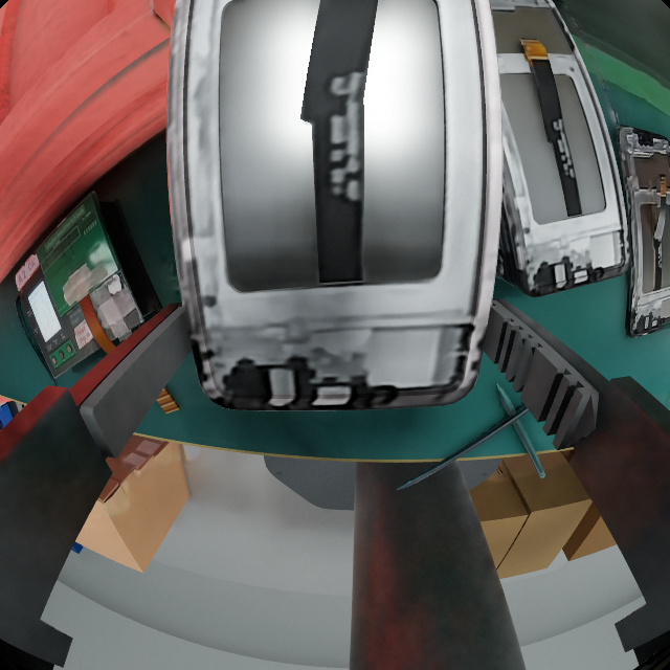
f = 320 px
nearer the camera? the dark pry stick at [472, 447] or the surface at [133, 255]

the surface at [133, 255]

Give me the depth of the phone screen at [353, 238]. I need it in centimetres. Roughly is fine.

7 cm

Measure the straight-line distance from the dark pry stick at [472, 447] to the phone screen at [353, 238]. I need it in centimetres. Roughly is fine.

20 cm

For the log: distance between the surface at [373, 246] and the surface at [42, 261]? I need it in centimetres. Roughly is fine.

24 cm

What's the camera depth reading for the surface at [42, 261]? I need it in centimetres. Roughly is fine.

16 cm

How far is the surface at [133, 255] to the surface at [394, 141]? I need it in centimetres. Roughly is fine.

20 cm

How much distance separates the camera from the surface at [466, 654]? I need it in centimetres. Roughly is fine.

14 cm

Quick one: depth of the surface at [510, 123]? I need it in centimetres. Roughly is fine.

11 cm

